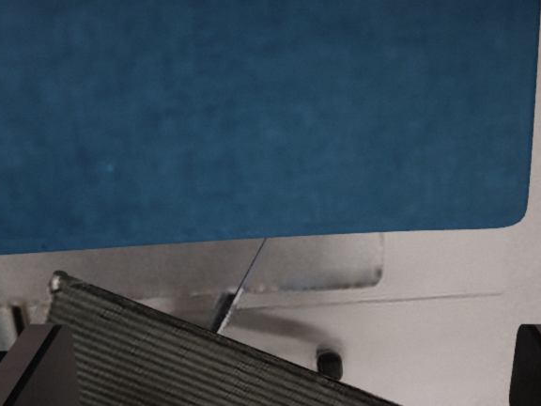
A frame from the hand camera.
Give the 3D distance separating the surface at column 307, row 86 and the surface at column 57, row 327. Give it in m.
0.317
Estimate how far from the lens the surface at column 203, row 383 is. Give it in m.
0.820
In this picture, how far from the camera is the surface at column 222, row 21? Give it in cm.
41.0
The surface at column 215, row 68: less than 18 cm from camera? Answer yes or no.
No
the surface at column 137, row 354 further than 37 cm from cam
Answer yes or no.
Yes
